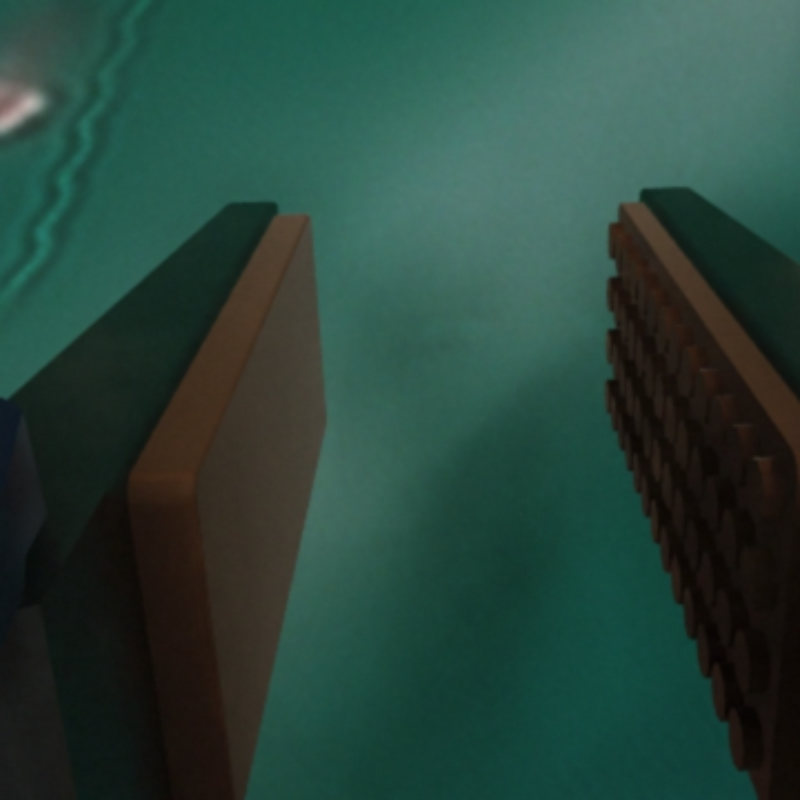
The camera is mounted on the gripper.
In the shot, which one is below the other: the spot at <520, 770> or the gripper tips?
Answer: In the shot, the spot at <520, 770> is below the gripper tips.
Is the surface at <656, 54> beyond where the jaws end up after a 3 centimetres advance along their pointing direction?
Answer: yes
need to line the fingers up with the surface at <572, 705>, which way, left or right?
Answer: right
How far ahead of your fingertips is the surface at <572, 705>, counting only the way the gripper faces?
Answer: About 0.011 metres along the axis.
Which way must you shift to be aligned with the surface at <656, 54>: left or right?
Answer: That's right.
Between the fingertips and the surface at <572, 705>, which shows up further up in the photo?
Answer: The fingertips are further up in the photo.
